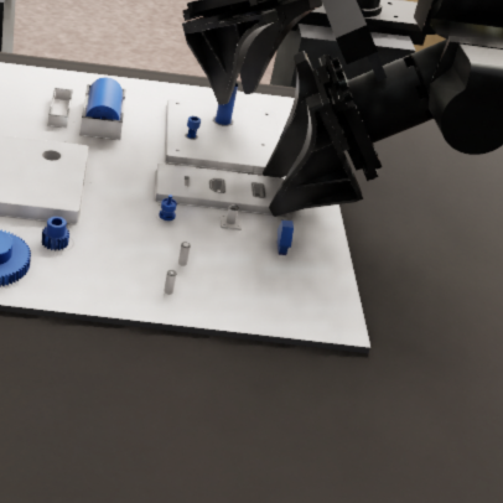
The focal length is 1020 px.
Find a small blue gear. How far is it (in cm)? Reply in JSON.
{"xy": [52, 233], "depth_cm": 81.0}
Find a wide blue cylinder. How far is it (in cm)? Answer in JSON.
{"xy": [97, 107], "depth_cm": 95.2}
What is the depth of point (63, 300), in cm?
76.8
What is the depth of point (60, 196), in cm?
85.6
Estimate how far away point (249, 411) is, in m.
0.70
